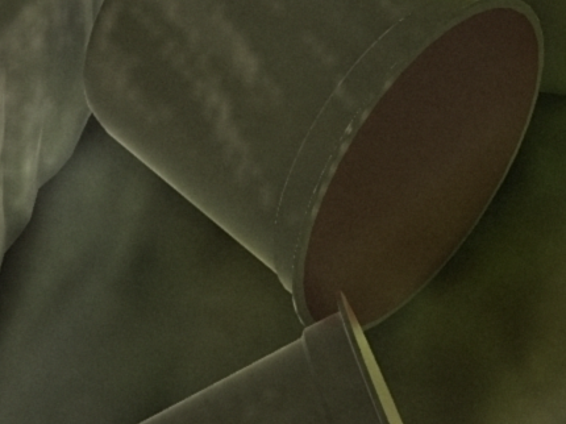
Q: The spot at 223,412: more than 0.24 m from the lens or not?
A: yes
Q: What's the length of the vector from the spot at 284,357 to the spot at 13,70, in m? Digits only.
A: 0.056
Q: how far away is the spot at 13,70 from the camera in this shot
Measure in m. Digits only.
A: 0.396
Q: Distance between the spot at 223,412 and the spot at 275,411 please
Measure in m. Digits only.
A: 0.007
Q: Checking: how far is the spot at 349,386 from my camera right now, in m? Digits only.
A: 0.360
